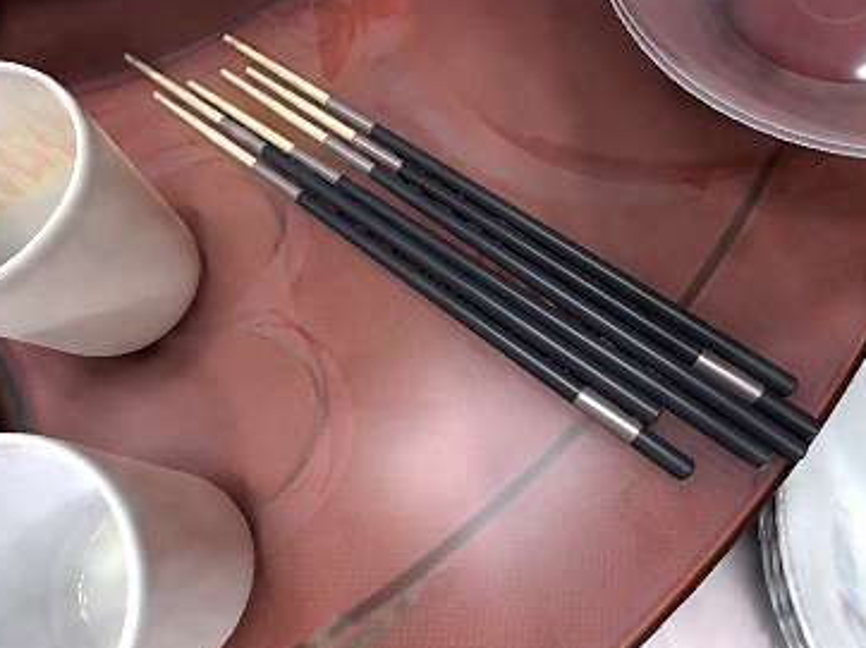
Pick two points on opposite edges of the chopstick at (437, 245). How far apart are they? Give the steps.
Physical span ≈ 26.5 cm
Endpoints: (187, 82), (770, 462)
Span in pixels = sqrt((770 - 187)^2 + (462 - 82)^2) = 696 px
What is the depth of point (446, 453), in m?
0.171
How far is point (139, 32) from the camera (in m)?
0.230
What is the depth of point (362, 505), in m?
0.168
